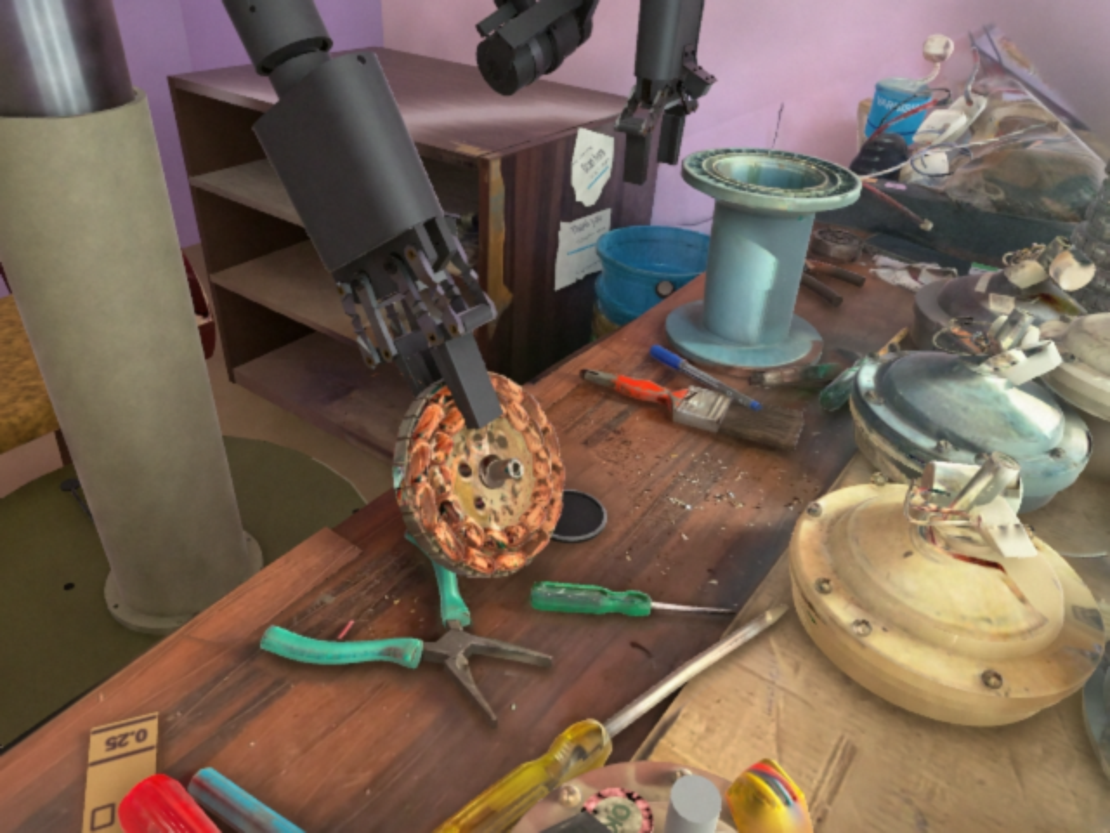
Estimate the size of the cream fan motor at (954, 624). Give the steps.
Actual size ≈ 17.6 cm
Endpoints: (878, 472), (1004, 723)
Size in pixels = sqrt((1004 - 878)^2 + (723 - 472)^2) = 281 px
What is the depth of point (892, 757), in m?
0.428
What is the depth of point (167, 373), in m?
0.820
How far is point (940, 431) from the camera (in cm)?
58.8
